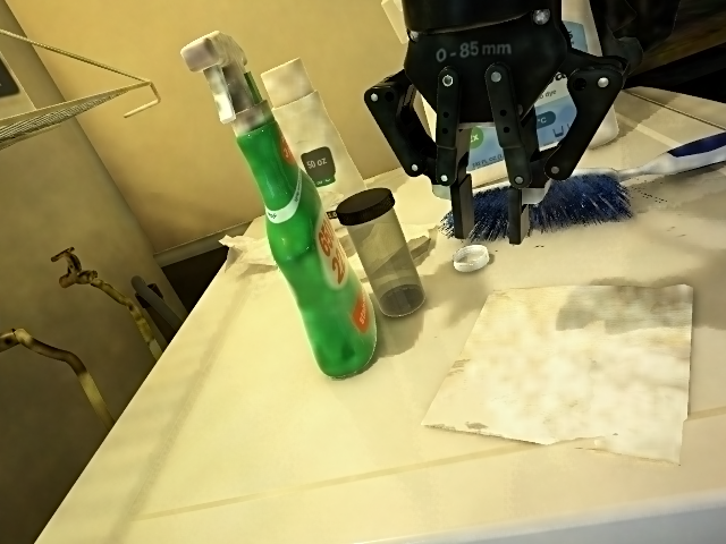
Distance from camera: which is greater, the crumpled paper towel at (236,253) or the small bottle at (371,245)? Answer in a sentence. Between the crumpled paper towel at (236,253) and the small bottle at (371,245), the one lying at greater depth is the crumpled paper towel.
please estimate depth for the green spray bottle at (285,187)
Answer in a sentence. Measured from the camera, the green spray bottle at (285,187) is 368 millimetres away.
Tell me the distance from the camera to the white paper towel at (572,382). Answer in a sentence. The white paper towel at (572,382) has a depth from the camera of 312 millimetres.
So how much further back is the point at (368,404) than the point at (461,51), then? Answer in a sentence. The front-to-back separation from the point at (461,51) back to the point at (368,404) is 106 millimetres.
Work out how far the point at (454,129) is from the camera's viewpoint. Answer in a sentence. From the lens, the point at (454,129) is about 275 millimetres away.
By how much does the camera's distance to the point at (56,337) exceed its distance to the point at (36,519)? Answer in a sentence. Relative to the point at (36,519), the point at (56,337) is further back by 114 millimetres.
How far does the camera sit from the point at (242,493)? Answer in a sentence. The z-distance from the camera to the point at (242,493) is 328 millimetres.
